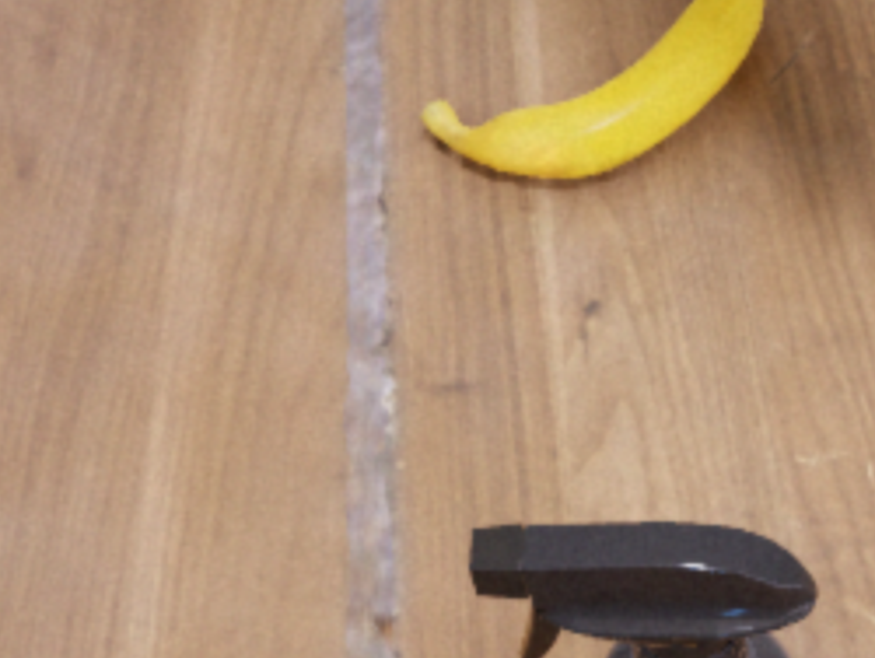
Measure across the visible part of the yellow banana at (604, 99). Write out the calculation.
Real size ≈ 14.1 cm
Edge pixels: (471, 157), (755, 35)
Size in pixels = sqrt((755 - 471)^2 + (157 - 35)^2) = 309 px
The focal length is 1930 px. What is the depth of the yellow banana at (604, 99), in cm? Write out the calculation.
Depth = focal length * real size / size in pixels = 1930 * 14.1 / 309 = 88.1 cm
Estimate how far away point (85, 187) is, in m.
0.948
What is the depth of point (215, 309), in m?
0.872
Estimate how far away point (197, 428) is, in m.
0.827
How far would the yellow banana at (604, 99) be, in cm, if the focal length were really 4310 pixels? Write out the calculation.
Depth = focal length * real size / size in pixels = 4310 * 14.1 / 309 = 196.7 cm
